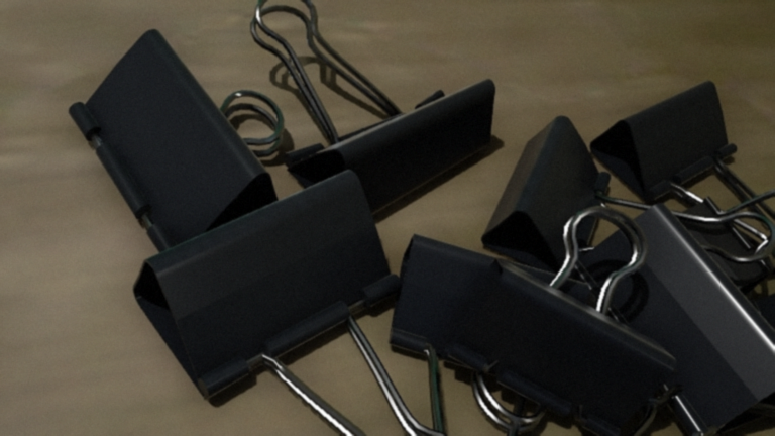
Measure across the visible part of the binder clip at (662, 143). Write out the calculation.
Real span ≈ 2.3 cm
Endpoints: (648, 107), (685, 203)
Span in pixels = √((685 - 648)² + (203 - 107)²) = 103 px
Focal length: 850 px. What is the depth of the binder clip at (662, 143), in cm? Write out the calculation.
Distance from the camera = focal length × real span / span in pixels = 850 × 2.3 / 103 = 19.0 cm
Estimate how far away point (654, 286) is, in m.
0.158
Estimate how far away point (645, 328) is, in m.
0.157
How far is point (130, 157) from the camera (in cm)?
16.0
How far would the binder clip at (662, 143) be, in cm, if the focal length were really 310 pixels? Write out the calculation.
Distance from the camera = focal length × real span / span in pixels = 310 × 2.3 / 103 = 6.9 cm
